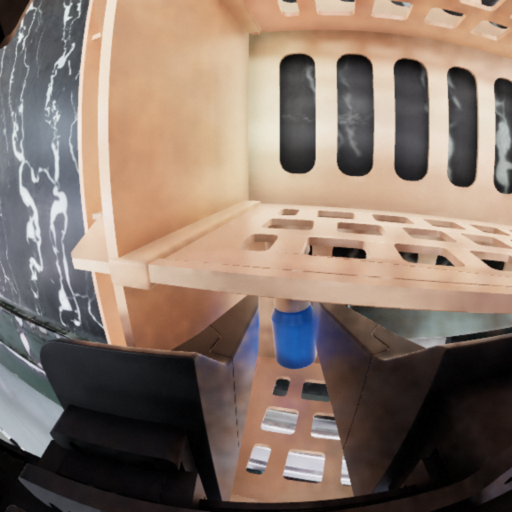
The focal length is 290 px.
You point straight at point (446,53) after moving seven centimetres right and eleven centimetres up.
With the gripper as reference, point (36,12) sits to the left.
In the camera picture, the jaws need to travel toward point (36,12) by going up.
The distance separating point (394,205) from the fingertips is six centimetres.
